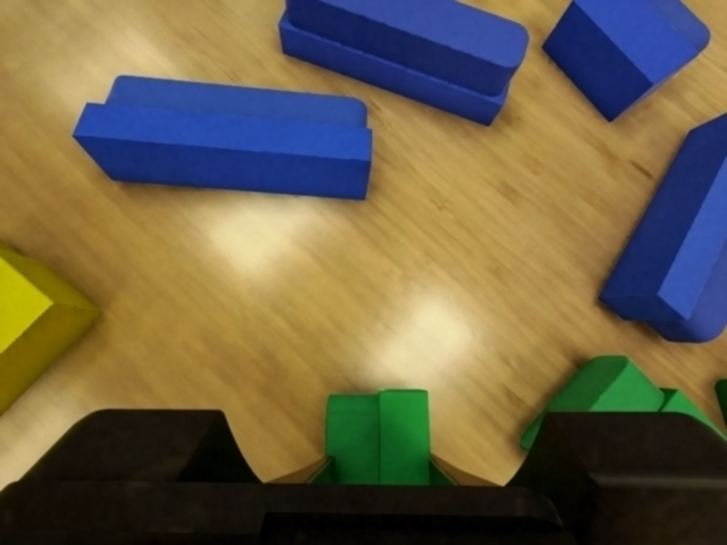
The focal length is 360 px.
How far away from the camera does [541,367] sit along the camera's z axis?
18.0 centimetres

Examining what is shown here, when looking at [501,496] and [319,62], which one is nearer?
[501,496]

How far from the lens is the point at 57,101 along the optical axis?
0.631ft

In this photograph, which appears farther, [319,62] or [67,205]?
[319,62]

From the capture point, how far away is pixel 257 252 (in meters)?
0.182

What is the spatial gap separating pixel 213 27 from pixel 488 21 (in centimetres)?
15.4

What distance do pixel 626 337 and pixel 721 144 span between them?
0.360ft

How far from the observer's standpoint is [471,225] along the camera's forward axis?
19.5cm

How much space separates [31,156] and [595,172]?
30.4cm

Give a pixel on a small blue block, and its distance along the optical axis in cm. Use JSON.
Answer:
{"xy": [659, 36], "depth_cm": 19.4}

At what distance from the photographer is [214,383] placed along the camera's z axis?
166mm

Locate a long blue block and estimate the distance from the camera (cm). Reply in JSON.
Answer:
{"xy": [264, 151], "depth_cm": 15.8}

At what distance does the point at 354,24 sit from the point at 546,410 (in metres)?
0.208

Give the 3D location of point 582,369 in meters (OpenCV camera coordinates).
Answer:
(0.106, 0.047, 0.176)

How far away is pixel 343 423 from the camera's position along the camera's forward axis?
0.139 metres

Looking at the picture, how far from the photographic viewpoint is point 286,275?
0.592ft

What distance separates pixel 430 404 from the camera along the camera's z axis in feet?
0.563

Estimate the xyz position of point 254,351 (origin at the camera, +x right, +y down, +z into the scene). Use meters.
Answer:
(-0.052, 0.037, 0.171)

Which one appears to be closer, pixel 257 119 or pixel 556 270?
pixel 257 119
